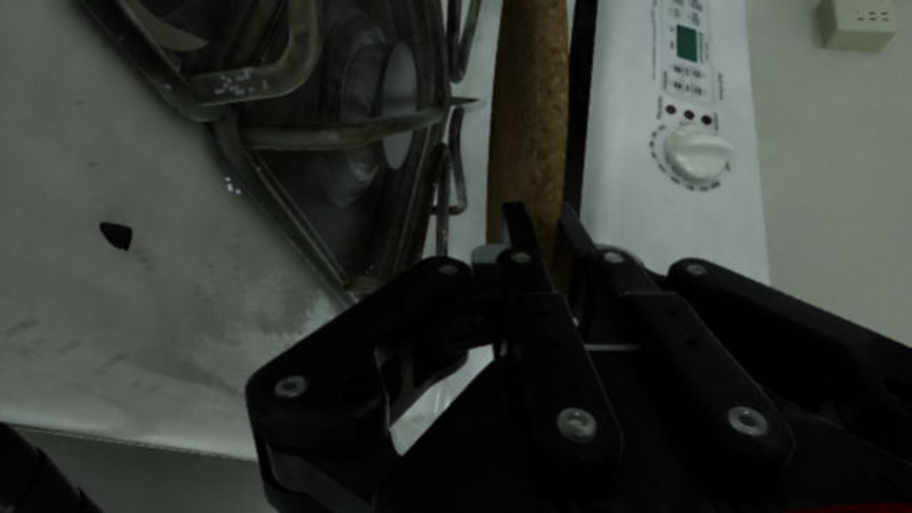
What is the depth value of the grate at (365,133) (cm)? Format: JSON
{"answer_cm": 14.9}
The oven knob: how wide (cm)? Format: JSON
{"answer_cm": 5.2}
Compute the depth of the oven knob in camera coordinates. [cm] Format: JSON
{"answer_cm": 41.2}
